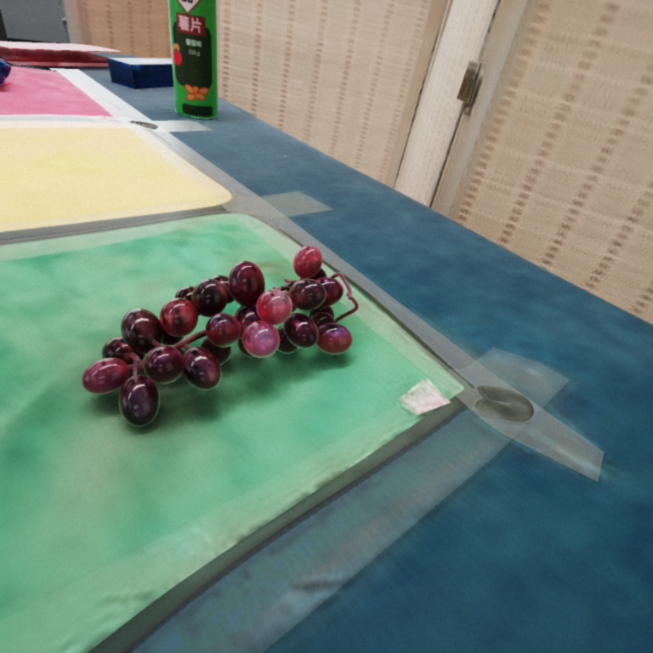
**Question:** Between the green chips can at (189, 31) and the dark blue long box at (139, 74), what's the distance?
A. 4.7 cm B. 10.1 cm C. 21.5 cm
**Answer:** C

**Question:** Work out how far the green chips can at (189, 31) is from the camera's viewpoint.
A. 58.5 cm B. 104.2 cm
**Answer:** A

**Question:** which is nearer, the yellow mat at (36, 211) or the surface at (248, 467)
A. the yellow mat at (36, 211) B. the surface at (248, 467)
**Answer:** B

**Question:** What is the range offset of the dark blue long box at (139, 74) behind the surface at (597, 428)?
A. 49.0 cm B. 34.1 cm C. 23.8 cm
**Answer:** A

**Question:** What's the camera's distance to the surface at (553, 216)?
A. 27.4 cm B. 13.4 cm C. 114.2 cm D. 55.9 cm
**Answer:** D

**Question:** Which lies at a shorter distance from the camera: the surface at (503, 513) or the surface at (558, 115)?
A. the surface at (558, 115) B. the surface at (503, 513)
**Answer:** B

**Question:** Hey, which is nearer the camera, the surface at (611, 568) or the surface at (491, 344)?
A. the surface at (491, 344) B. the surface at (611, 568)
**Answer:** B

